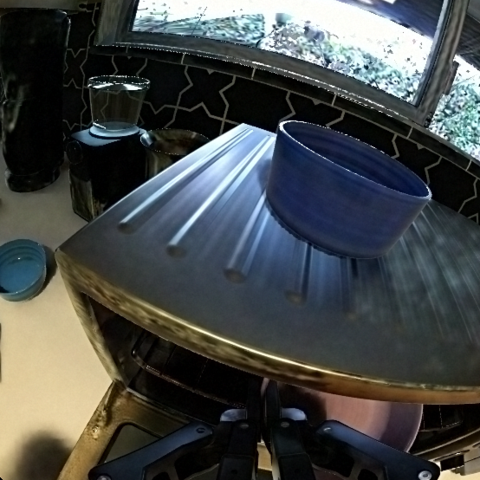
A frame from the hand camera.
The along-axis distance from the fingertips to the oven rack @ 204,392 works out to 0.6 inches.
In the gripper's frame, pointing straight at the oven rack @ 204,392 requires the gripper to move down.
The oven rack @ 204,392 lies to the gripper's left.
